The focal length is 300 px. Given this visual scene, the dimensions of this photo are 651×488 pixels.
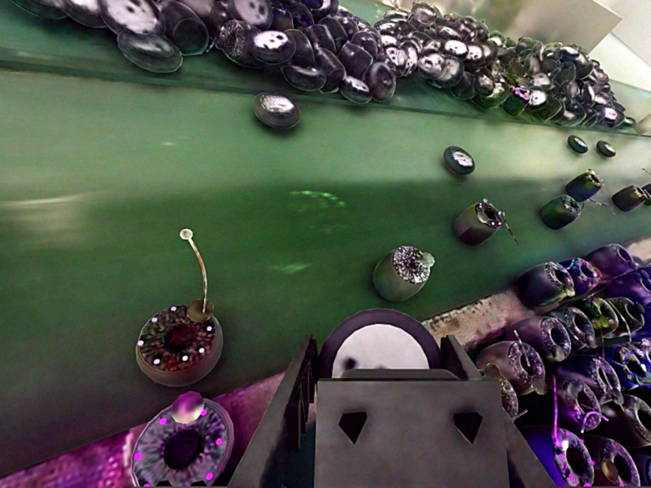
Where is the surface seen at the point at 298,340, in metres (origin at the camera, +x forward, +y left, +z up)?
(0.273, 0.021, -0.087)

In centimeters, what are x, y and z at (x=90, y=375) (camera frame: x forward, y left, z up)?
(22.8, 15.6, -9.0)

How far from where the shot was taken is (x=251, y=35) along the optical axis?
0.407 metres

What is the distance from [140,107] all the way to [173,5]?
0.140m

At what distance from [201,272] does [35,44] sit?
308mm

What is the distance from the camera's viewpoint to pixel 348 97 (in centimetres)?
46.5

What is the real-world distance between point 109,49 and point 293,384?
0.450 m

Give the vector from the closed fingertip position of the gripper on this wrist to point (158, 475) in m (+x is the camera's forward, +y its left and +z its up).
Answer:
(0.020, 0.111, -0.063)

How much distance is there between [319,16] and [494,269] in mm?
499

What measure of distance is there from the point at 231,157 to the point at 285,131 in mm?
89

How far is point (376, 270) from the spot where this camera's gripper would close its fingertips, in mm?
175

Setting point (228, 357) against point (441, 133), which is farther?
point (441, 133)

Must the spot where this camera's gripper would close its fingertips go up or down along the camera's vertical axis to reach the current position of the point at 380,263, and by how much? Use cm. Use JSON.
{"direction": "up", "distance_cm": 3.4}

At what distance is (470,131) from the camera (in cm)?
57.1

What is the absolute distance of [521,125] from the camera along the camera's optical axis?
672 millimetres

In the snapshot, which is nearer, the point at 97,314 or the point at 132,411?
the point at 132,411

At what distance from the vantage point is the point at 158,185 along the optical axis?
318mm

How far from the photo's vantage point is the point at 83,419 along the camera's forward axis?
0.709ft

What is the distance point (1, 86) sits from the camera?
1.077 ft

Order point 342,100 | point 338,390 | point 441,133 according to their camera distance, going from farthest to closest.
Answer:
point 441,133 → point 342,100 → point 338,390

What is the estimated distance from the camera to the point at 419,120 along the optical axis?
20.87 inches

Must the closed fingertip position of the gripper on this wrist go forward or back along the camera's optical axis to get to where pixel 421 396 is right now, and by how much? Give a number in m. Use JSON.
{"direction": "back", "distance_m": 0.104}

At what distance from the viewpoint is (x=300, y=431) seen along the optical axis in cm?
11.3

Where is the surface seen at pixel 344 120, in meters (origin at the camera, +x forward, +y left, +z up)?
(0.462, -0.036, 0.194)

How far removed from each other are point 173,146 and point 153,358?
9.29 inches

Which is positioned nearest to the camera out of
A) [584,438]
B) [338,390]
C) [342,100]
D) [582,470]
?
[338,390]

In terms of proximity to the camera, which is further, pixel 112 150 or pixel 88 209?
pixel 112 150
